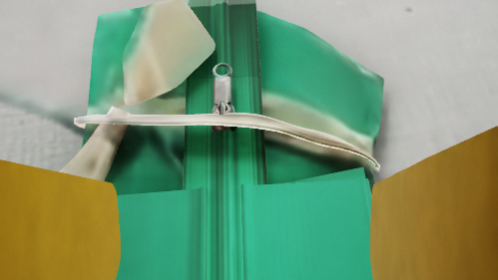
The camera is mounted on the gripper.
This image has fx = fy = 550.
How far is the spot at pixel <184, 153> beyond where the jaws currently end, along the gripper axis? Spell it out.
Answer:
Seventy-two millimetres.
How much farther forward along the approach axis is the spot at pixel <323, 126> than the fingertips? Spell it out.
Answer:
Ninety-three millimetres.
Say whether the spot at pixel <271, 44> is less than 80 millimetres from the pincer tips. Reply YES or NO.
Answer:
NO.
how much do we shift the wrist sideways to center the fingers on the spot at pixel <184, 153>
Spell it out.
Answer:
Left twenty-four millimetres.
Measure the sideways offset of the spot at pixel <323, 126> from the jaws. Spell it out.
Answer:
Right twenty-one millimetres.
